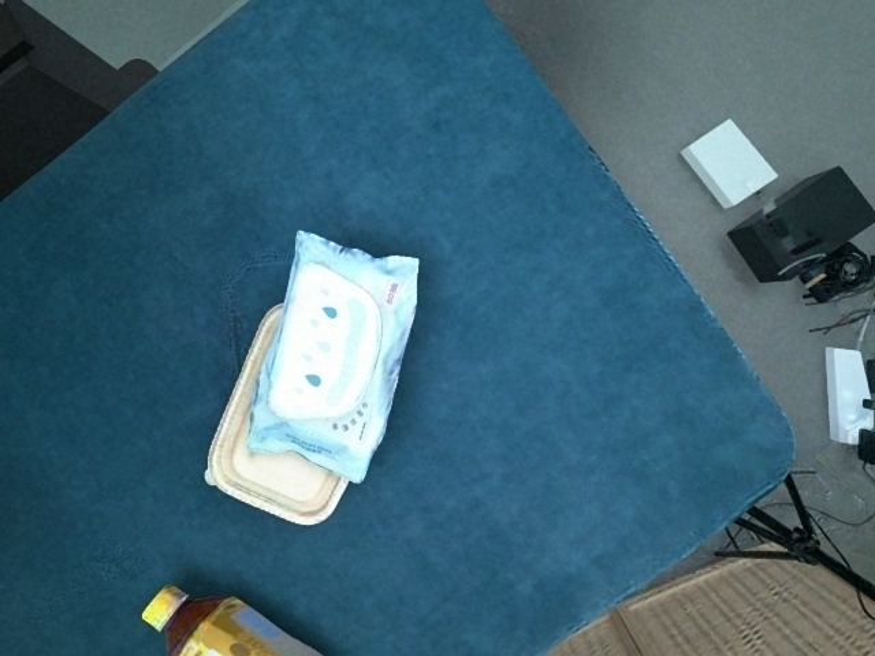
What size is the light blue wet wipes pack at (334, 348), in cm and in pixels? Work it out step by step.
Physical size: about 18.2 cm
Opposite edges: (307, 458), (359, 250)
Apparent size = sqrt((359 - 307)^2 + (458 - 250)^2) = 214 px
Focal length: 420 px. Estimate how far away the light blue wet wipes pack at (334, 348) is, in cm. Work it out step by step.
Depth = focal length * physical size / apparent size = 420 * 18.2 / 214 = 35.7 cm
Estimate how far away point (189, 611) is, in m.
0.401
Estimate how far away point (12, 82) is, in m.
0.433
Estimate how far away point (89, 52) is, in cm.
58.2
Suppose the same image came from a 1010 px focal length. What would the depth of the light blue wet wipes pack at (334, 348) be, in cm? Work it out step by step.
Depth = focal length * physical size / apparent size = 1010 * 18.2 / 214 = 85.9 cm
